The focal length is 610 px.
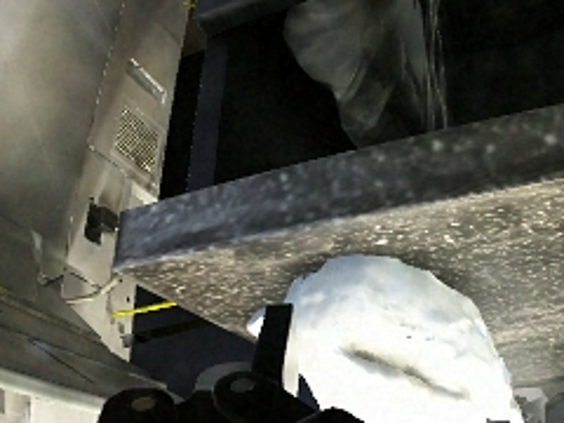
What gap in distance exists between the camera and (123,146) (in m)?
0.837

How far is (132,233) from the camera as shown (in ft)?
0.991

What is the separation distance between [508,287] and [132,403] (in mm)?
251

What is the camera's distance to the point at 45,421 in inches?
23.88

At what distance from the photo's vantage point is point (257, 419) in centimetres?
10.0

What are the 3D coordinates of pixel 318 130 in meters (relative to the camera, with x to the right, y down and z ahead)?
(0.030, -0.068, 0.510)

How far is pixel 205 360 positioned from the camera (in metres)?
1.010

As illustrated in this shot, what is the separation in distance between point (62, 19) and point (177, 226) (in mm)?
596

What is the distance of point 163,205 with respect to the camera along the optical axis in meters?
0.300

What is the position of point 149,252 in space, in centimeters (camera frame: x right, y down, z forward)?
(-6.5, 2.0, 29.1)

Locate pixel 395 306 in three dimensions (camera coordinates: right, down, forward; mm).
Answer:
(49, 41, 258)

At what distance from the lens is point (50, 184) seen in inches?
27.51

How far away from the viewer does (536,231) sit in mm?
248

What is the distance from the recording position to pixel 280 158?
0.429 meters

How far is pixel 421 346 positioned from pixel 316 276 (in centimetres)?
5.7
